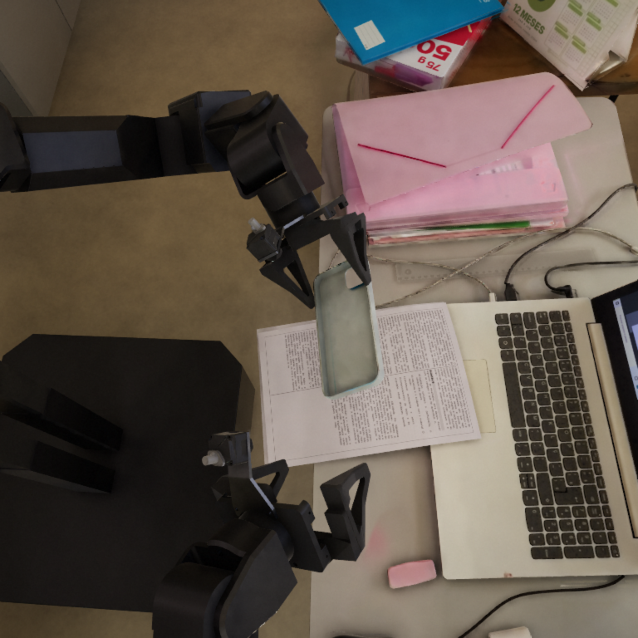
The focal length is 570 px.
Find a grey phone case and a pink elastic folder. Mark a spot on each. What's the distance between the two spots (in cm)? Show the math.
Grey phone case: at (339, 328), depth ≈ 66.8 cm
Pink elastic folder: at (391, 169), depth ≈ 86.1 cm
Difference in the image plane ≈ 25.2 cm
Depth difference = 86.1 - 66.8 = 19.3 cm
Distance = √(difference in the image plane² + depth difference²) = √(25.2² + 19.3²) = 31.7 cm
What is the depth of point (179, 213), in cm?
184.5
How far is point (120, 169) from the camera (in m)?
0.749
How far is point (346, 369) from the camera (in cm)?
64.2
